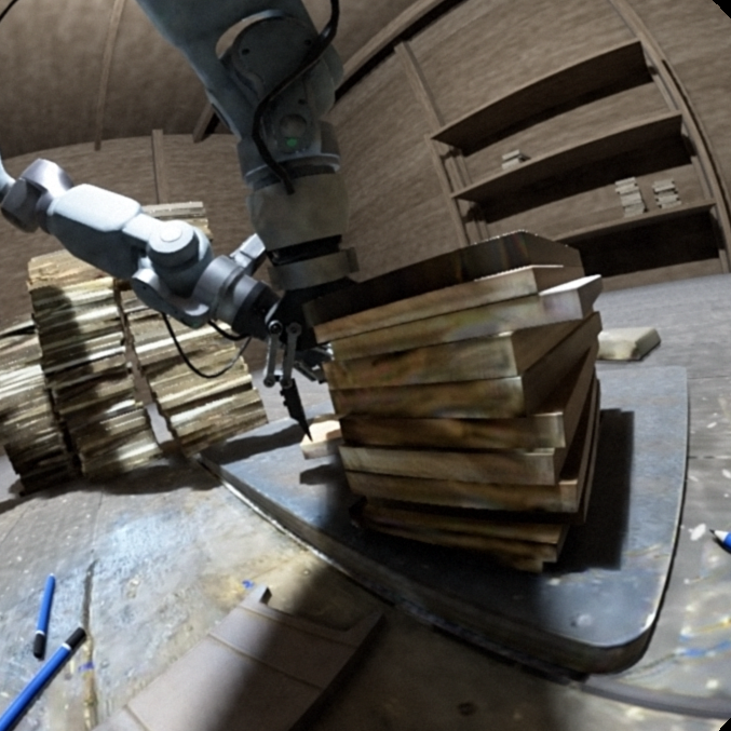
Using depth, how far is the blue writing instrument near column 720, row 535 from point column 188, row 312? 460 mm
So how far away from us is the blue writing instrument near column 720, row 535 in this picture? 93 mm
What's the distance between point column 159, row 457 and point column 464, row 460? 647 mm
